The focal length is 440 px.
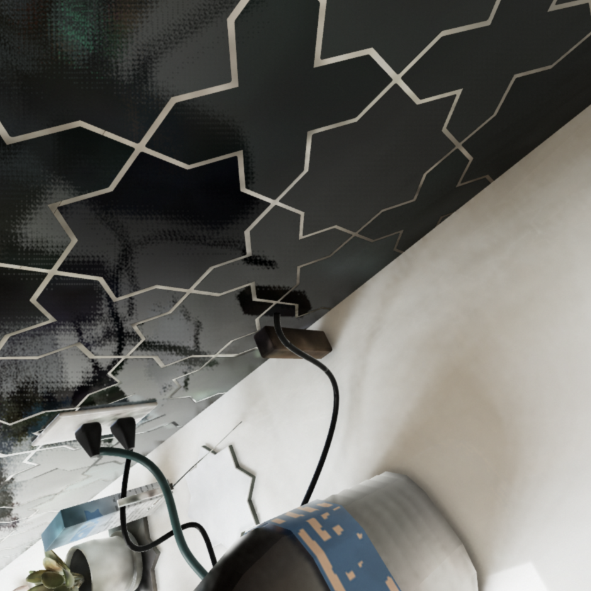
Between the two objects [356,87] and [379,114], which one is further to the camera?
[379,114]

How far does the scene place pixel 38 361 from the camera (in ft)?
1.177

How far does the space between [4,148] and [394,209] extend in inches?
11.31

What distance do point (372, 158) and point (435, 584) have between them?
332mm

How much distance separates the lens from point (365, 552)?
319 millimetres

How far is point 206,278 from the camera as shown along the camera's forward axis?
0.358 m

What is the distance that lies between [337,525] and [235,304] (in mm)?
206

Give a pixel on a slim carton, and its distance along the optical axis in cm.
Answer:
(59, 535), 56.1 cm

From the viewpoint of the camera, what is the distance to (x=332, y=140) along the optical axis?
283mm

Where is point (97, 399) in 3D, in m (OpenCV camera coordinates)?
(-0.208, 0.110, 0.467)

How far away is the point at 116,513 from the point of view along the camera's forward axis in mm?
609

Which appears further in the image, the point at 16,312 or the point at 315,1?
the point at 16,312

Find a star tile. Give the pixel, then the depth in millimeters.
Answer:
(150, 564), 683 millimeters

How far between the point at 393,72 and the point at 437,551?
0.371 metres

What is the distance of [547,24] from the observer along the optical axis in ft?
0.904

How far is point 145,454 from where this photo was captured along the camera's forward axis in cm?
72.0

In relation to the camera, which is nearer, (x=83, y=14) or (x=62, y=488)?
(x=83, y=14)

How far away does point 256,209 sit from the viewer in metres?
0.311

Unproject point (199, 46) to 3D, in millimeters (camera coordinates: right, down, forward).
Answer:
(-43, -110, 199)
